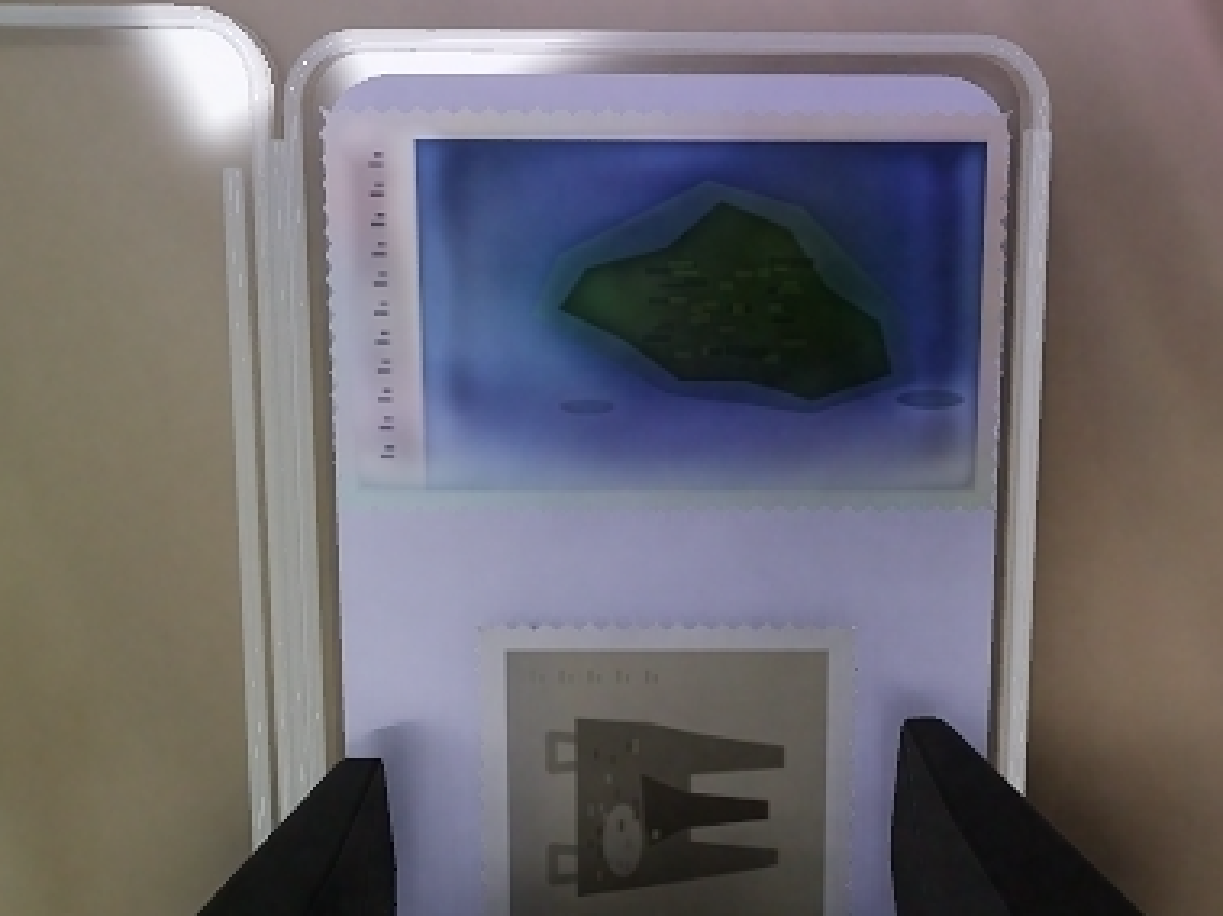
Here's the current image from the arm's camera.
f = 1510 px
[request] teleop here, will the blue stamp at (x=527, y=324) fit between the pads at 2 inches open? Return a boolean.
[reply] true
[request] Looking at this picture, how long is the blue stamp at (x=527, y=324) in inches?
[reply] 2.0 inches
